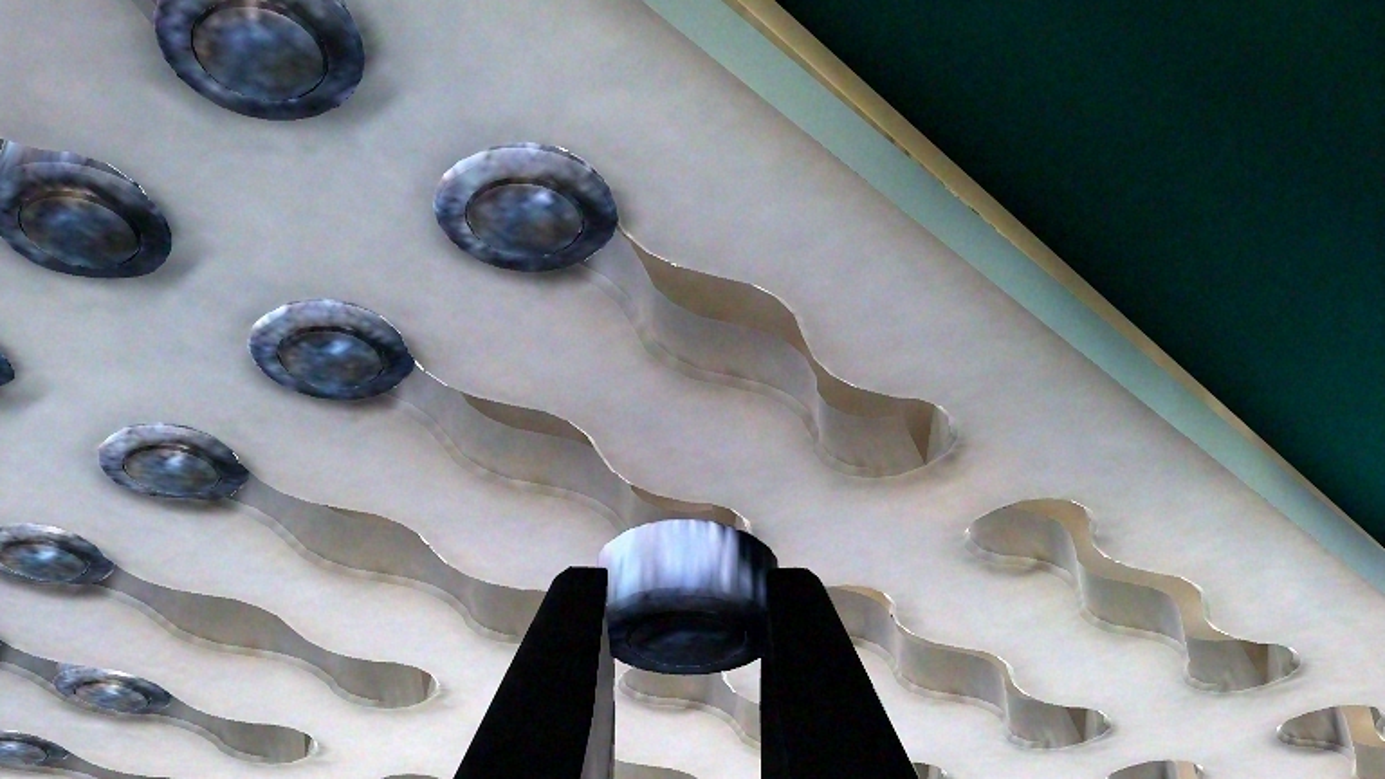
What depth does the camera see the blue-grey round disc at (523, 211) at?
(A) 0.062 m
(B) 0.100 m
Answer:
B
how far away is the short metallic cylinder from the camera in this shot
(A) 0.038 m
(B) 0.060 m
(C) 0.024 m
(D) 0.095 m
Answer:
D
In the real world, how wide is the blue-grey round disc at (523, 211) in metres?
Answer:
0.012 m.
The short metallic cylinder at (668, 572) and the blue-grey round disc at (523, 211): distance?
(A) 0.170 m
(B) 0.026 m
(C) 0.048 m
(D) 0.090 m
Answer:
B
